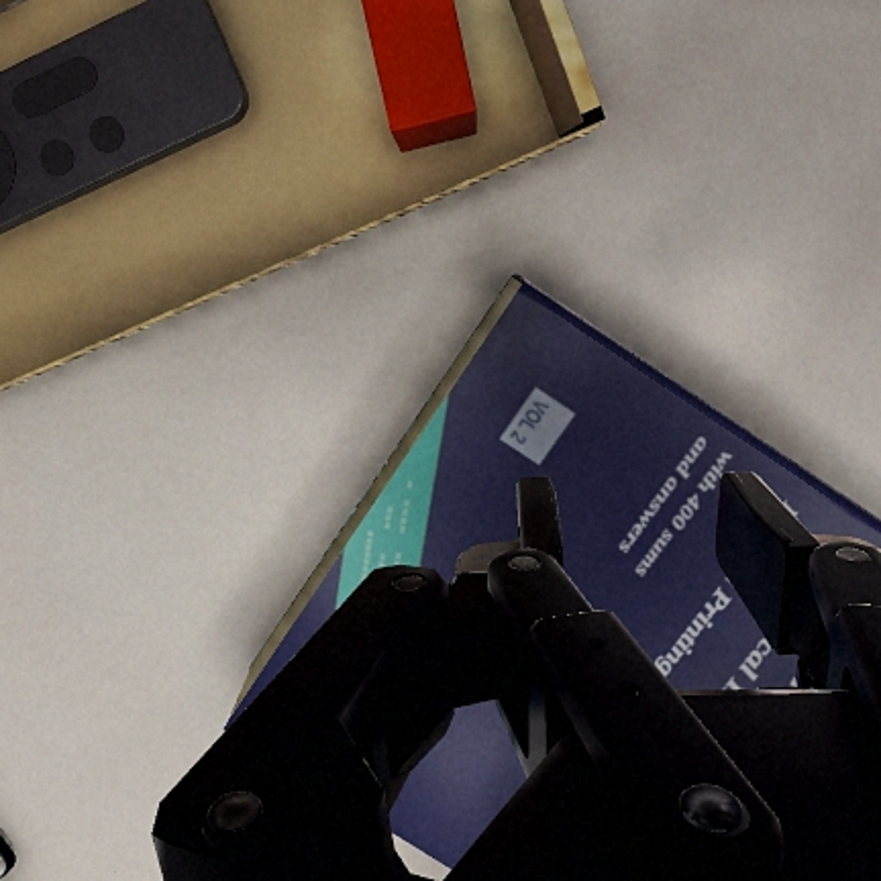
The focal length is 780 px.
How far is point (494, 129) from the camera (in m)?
0.274
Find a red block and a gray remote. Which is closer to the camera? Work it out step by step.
Red block: pixel (423, 98), depth ≈ 24.4 cm
Gray remote: pixel (117, 100), depth ≈ 27.0 cm
Compare the depths: 24.4 < 27.0
Closer: red block
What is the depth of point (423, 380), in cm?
29.2
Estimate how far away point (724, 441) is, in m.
0.251
